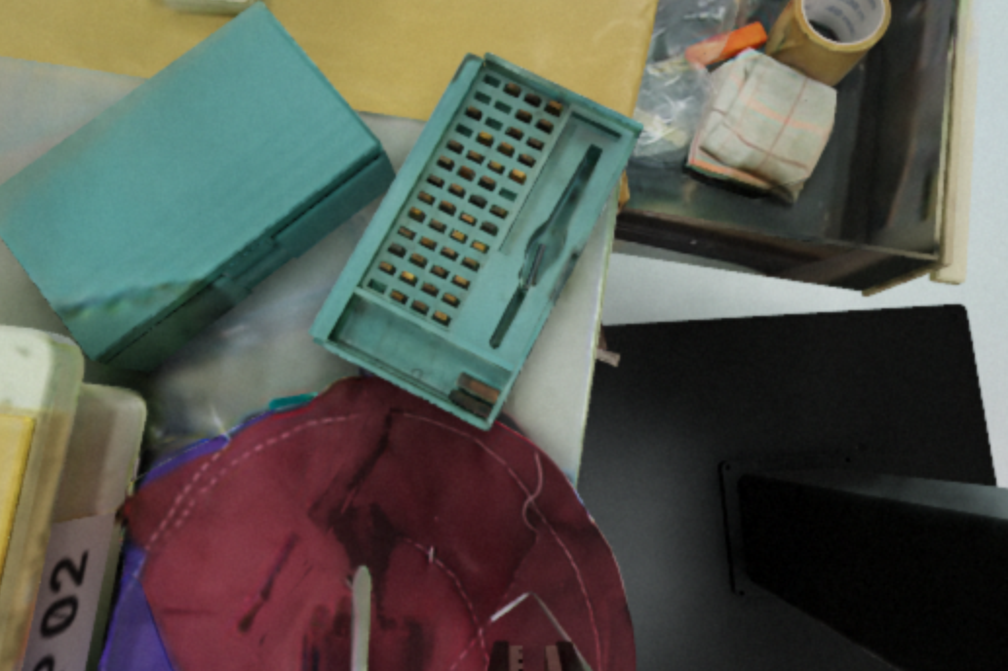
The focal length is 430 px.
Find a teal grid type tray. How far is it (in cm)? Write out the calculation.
Location: (507, 315)
Endpoints: (397, 386), (553, 82)
Span in pixels = √((553 − 397)² + (386 − 82)²) = 342 px
True span ≈ 12.0 cm
Distance from the camera = focal length × true span / span in pixels = 430 × 12.0 / 342 = 15.1 cm
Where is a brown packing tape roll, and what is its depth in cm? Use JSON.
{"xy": [810, 55], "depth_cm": 41.7}
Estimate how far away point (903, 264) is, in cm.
37.1
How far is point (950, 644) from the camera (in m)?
0.294
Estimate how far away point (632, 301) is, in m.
0.936
